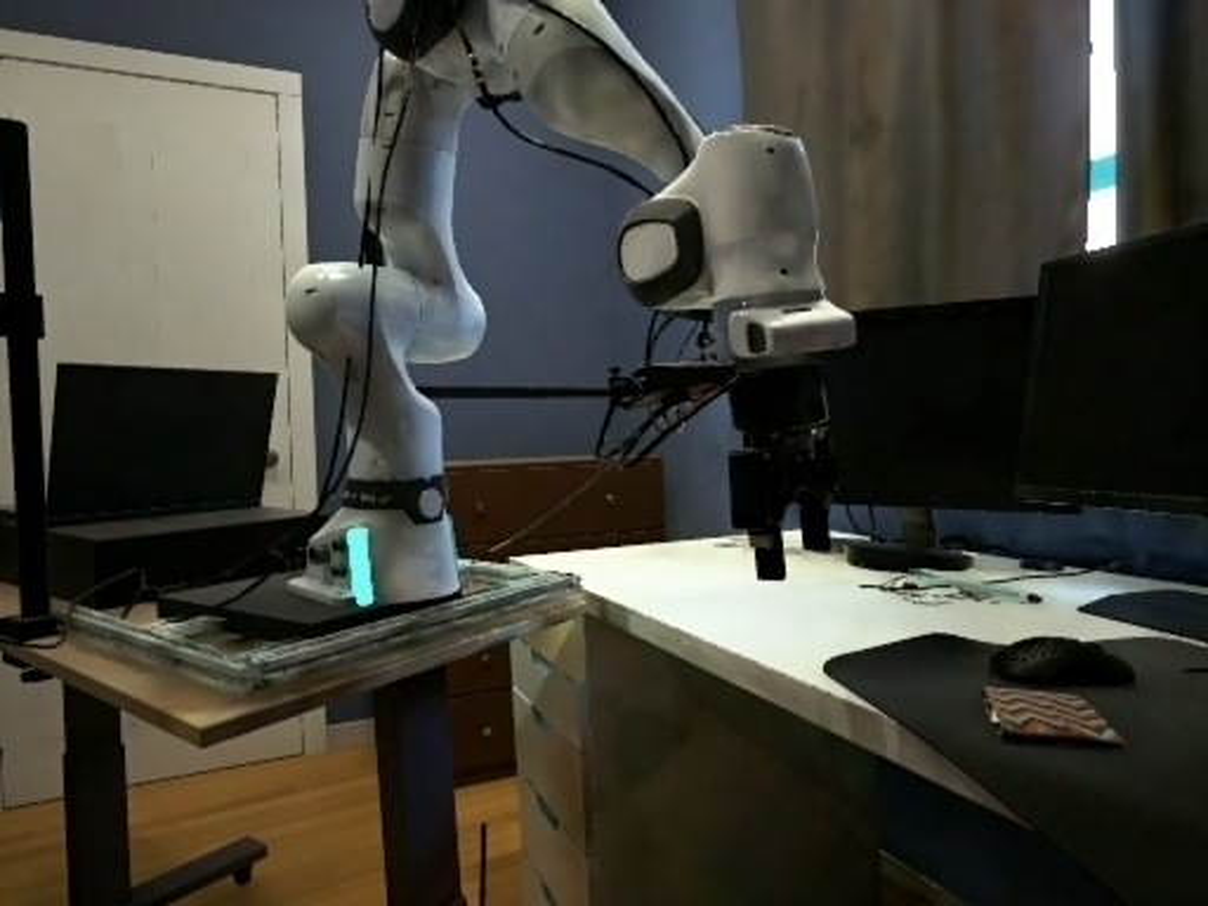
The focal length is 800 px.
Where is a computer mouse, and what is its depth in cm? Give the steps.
Position in the image: (1039, 654)
Edges: (1061, 637), (1061, 686)
Apparent size = 686 - 637 = 49 px
True size ~ 4.6 cm
Depth = focal length * true size / apparent size = 800 * 4.6 / 49 = 75.1 cm
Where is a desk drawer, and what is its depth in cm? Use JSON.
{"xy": [548, 857], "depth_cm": 141.5}
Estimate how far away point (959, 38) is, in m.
1.429
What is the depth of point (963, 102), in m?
1.426
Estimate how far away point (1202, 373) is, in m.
0.903
